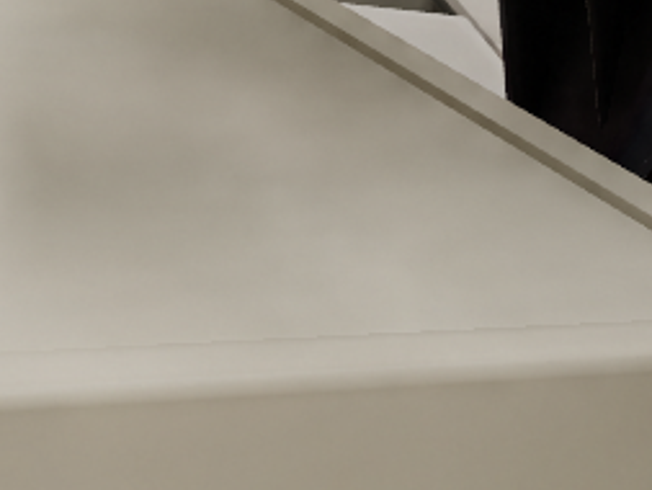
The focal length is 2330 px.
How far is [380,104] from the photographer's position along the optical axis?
0.39 m

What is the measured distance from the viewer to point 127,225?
1.029 feet

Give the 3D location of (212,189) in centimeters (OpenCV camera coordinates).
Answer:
(-1.6, -0.8, 33.4)

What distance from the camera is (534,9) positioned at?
1.477 feet

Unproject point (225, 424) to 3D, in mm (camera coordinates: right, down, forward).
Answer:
(-11, 21, 268)

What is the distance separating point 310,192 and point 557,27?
0.13m

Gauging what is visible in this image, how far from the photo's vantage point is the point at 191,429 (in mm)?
266

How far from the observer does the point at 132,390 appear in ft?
0.85

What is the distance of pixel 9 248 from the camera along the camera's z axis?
0.30m

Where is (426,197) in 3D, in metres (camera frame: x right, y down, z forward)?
(0.015, -0.007, 0.347)

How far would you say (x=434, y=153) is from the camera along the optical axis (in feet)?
1.21

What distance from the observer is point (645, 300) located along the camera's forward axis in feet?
1.05

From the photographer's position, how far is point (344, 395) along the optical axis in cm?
27.5
